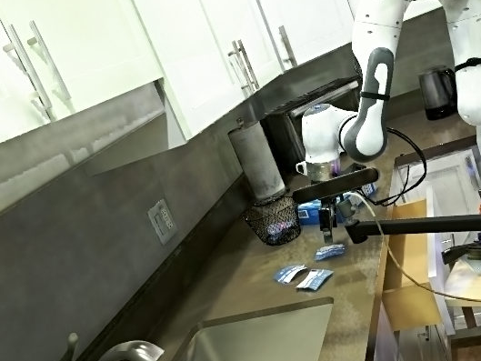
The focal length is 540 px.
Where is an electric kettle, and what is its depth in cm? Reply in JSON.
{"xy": [442, 93], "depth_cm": 227.3}
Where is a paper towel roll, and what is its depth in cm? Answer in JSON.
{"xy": [251, 154], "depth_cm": 207.8}
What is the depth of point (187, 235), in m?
1.78
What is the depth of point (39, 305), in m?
1.16
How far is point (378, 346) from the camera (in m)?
1.16
